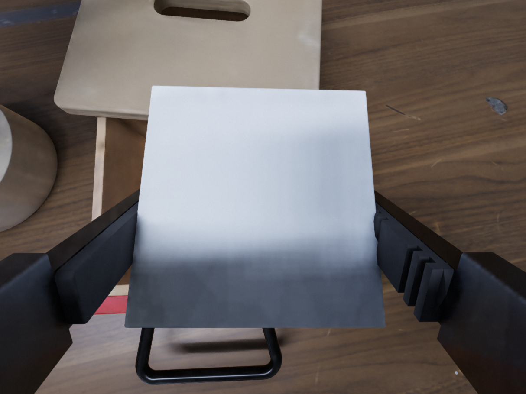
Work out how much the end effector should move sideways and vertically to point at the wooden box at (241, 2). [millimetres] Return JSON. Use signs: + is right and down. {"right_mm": -9, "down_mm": -93}
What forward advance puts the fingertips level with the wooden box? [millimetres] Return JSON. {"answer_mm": 100}
